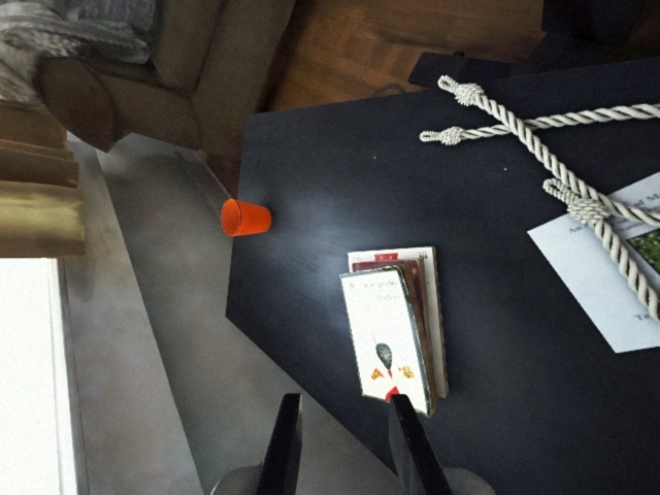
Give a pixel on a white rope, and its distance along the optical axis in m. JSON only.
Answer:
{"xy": [584, 205], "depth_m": 0.211}

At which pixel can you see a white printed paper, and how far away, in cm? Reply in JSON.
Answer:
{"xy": [608, 295], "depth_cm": 21.3}

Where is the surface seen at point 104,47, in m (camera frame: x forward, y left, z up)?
(0.756, 0.726, 0.643)

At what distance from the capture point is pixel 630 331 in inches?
8.12

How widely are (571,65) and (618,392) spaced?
62.0cm

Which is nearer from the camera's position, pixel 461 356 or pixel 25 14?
pixel 461 356

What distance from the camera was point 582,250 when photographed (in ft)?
0.732

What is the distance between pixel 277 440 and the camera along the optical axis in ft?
0.232

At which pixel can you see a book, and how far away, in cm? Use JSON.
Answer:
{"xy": [384, 306], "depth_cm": 31.0}

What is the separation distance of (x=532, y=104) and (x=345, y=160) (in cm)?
23.8

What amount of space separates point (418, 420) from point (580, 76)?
333mm

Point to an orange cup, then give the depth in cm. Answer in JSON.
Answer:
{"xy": [233, 209], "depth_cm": 51.3}

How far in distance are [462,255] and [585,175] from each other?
0.129 meters

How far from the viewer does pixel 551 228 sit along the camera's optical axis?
0.775ft

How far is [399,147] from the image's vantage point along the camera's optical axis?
335 mm

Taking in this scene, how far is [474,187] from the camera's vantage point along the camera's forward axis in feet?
0.914

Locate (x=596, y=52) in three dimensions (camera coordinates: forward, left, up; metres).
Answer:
(0.461, -0.524, 0.384)

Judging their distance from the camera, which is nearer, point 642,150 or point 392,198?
point 642,150

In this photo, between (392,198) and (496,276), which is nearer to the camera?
(496,276)

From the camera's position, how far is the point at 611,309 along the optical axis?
0.699 ft

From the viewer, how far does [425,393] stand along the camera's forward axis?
0.275 m
